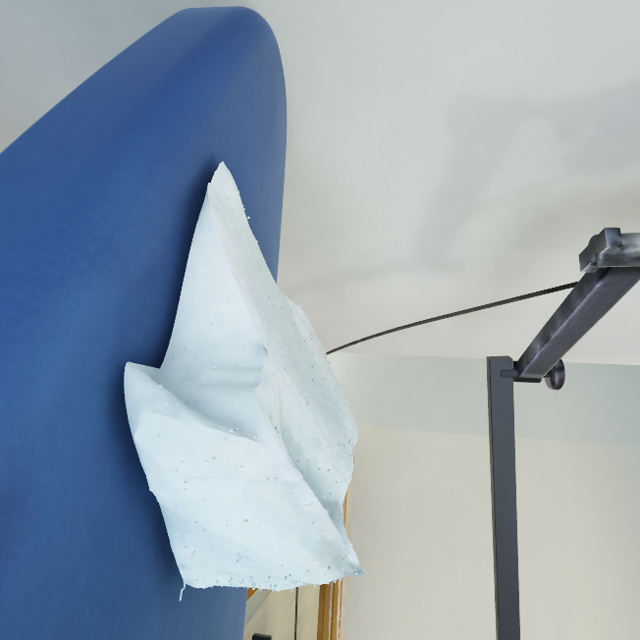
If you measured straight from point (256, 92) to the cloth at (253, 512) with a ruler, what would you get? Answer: 202 mm.
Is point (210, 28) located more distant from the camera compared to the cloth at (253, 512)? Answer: Yes.
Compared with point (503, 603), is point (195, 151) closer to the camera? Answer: Yes.
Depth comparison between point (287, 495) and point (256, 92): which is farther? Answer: Point (256, 92).
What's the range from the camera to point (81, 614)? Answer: 100 mm.
